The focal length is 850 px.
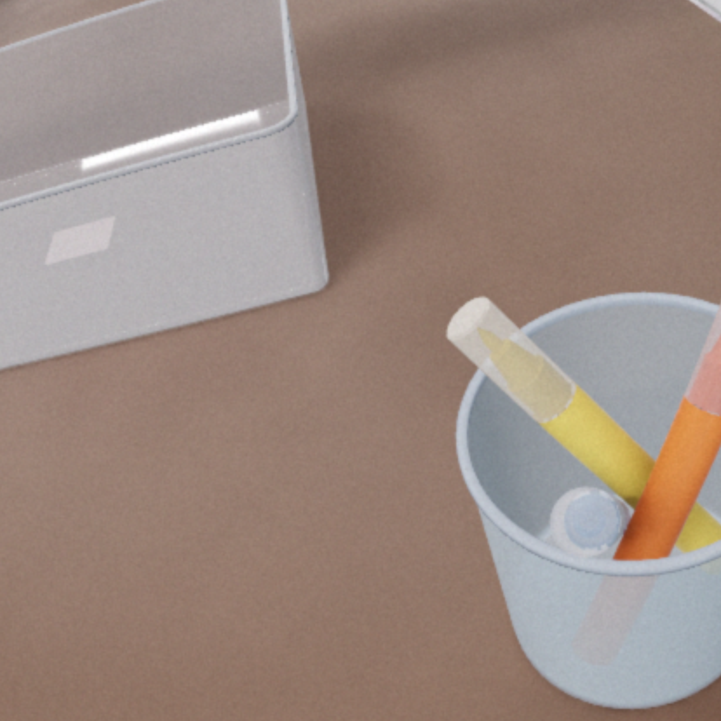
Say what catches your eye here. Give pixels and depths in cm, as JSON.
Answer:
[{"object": "clear box", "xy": [157, 215], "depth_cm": 37.1}, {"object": "yellow cylinder", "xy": [549, 385], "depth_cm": 21.4}]

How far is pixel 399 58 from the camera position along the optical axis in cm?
59.4

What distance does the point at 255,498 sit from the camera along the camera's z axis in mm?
340

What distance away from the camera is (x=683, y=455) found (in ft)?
0.694

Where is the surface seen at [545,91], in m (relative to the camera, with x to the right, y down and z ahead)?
(0.119, -0.170, 0.512)

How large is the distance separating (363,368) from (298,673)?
0.145 m

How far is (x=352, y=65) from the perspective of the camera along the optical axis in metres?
0.603

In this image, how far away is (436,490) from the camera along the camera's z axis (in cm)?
32.3

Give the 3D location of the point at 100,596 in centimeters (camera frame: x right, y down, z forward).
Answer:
(-10.2, 9.6, 32.0)

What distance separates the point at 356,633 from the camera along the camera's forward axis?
0.288 metres

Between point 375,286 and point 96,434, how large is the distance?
0.153 meters

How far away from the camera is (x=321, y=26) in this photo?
26.43 inches

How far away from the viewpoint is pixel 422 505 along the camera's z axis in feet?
1.047
